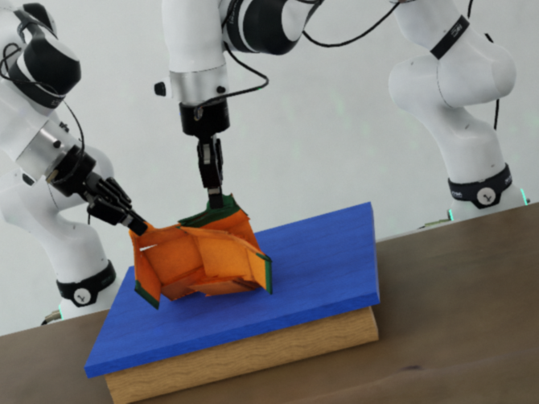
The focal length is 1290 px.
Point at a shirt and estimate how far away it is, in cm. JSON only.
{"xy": [195, 262], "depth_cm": 211.9}
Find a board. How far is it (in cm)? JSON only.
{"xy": [345, 272], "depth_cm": 206.8}
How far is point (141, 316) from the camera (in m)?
2.168
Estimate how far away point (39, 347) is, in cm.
244.3
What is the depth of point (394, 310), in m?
2.086
